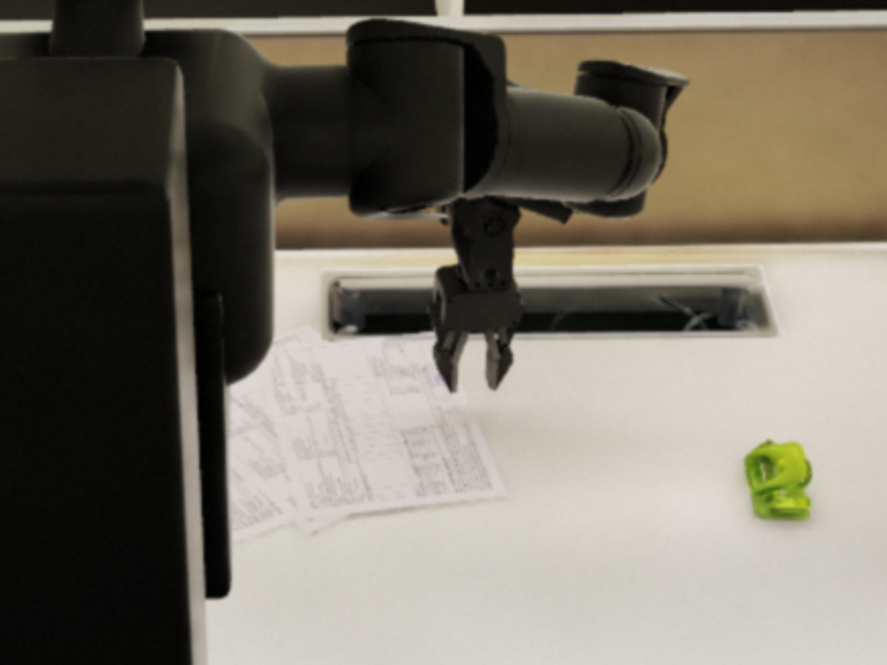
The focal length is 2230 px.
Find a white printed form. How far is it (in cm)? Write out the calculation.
Location: (336, 448)
Edges: (276, 434), (473, 412)
Size in pixels = √((473 - 276)² + (434 - 412)²) = 198 px
Physical size ≈ 21.1 cm
Depth = focal length · physical size / size in pixels = 2230 · 21.1 / 198 = 237.6 cm
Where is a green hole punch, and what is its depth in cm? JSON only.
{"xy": [780, 474], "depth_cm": 221.3}
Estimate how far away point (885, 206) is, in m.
2.585
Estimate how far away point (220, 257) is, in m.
1.574
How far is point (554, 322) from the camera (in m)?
2.577
